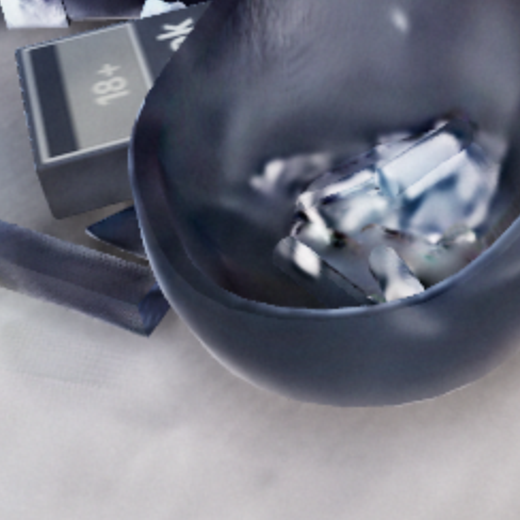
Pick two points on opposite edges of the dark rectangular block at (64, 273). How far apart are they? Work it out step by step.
Physical size ~ 1.4 cm
Edge pixels: (54, 304), (75, 245)
Size in the image = sqrt((75 - 54)**2 + (304 - 245)**2) = 63 px
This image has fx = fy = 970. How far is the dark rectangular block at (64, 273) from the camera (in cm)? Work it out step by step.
Distance = focal length * physical size / size in the image = 970 * 1.4 / 63 = 21.6 cm
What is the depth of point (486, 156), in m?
0.217
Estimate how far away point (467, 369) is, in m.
0.177
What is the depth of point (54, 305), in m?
0.221
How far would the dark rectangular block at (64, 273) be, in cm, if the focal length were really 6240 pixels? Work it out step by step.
Distance = focal length * physical size / size in the image = 6240 * 1.4 / 63 = 138.7 cm
